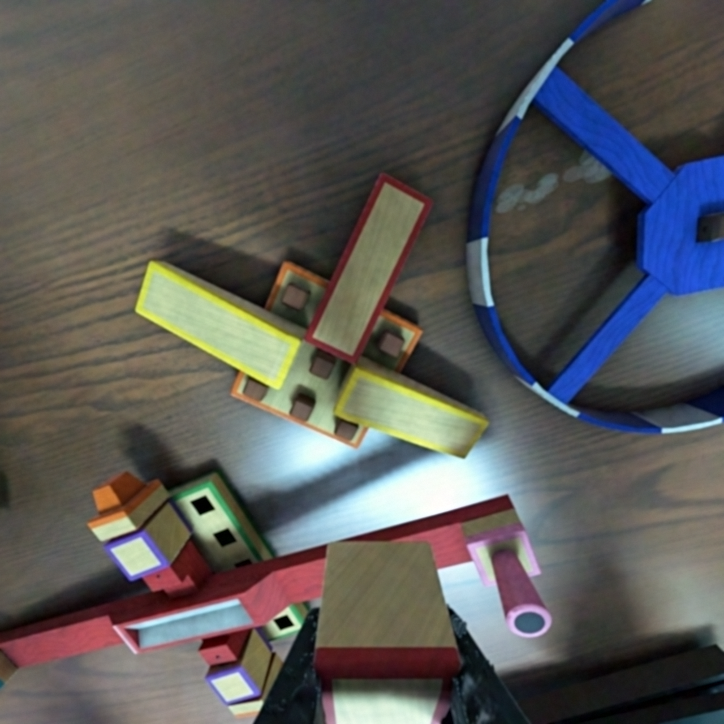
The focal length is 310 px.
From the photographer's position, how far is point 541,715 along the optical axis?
0.280 m

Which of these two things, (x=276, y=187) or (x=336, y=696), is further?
(x=276, y=187)

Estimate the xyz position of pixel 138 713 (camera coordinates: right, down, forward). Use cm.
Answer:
(-22.6, 35.6, 31.5)

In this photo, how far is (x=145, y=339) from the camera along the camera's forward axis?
0.214 meters

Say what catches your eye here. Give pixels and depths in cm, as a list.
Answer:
- yellow-edged wooden block [201,317]: 17.3 cm
- orange wooden block [129,511]: 19.6 cm
- plank [168,618]: 22.2 cm
- flywheel [693,194]: 16.8 cm

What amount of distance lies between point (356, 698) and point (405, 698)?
11mm

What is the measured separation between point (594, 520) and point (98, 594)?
1.411ft

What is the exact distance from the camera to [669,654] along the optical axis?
0.971ft

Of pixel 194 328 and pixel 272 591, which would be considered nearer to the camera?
pixel 194 328

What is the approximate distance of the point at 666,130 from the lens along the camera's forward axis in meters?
0.183

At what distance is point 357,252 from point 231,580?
0.235 meters

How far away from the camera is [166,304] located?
0.175 metres

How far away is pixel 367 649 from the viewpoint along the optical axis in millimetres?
68

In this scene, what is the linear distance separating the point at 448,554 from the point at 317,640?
0.144 m

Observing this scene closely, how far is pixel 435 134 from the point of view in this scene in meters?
0.183

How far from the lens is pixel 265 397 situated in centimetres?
20.9

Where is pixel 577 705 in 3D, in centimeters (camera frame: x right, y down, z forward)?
(19.3, 30.7, 27.8)

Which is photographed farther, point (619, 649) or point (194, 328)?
point (619, 649)
